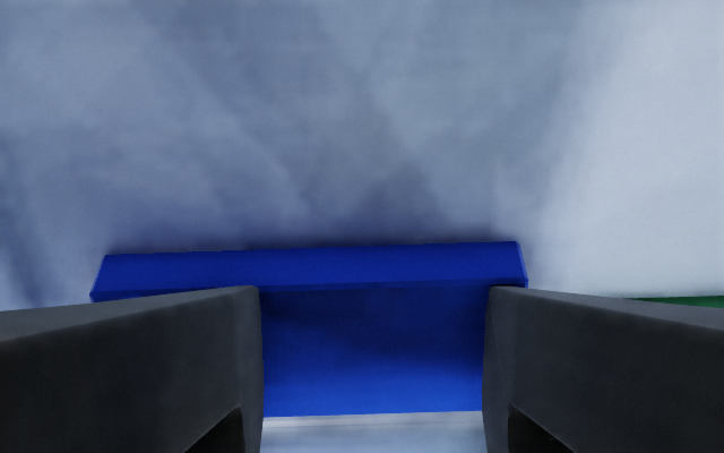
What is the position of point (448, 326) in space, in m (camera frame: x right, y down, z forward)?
(0.009, 0.011, 0.088)

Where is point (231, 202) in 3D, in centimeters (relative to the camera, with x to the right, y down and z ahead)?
(-1.3, -0.2, 8.6)

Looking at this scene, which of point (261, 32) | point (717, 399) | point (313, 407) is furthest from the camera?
point (313, 407)

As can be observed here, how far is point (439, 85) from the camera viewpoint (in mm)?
78

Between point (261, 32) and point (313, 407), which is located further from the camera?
point (313, 407)

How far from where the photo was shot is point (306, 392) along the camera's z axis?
0.09m

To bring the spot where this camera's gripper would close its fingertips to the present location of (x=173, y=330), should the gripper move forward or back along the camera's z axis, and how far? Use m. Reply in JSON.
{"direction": "back", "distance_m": 0.037}

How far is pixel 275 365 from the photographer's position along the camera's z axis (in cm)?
9.1

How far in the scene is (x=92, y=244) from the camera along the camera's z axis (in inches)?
3.50

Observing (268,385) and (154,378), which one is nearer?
(154,378)

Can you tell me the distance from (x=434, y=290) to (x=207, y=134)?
0.090ft

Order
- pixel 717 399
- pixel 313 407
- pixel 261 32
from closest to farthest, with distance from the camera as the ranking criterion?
1. pixel 717 399
2. pixel 261 32
3. pixel 313 407

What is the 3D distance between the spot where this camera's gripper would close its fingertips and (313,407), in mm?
13

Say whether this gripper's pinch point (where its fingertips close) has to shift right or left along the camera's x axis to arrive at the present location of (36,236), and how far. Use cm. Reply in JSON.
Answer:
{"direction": "left", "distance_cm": 3.5}

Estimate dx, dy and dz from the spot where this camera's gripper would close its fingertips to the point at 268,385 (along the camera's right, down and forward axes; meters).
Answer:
(-0.012, 0.005, 0.005)

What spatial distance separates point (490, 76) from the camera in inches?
3.03

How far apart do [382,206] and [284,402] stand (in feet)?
0.09

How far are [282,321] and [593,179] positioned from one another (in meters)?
0.04

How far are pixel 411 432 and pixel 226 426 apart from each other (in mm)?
39

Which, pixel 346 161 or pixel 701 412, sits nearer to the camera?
pixel 701 412

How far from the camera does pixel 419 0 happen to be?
2.85 inches

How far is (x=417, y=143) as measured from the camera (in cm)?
8.1

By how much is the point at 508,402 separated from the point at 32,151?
2.01 inches

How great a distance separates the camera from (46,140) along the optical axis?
0.08 metres

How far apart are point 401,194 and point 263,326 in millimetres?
20

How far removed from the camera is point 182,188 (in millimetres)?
84

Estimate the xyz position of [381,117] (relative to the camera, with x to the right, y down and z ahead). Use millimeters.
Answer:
(2, -10, 80)
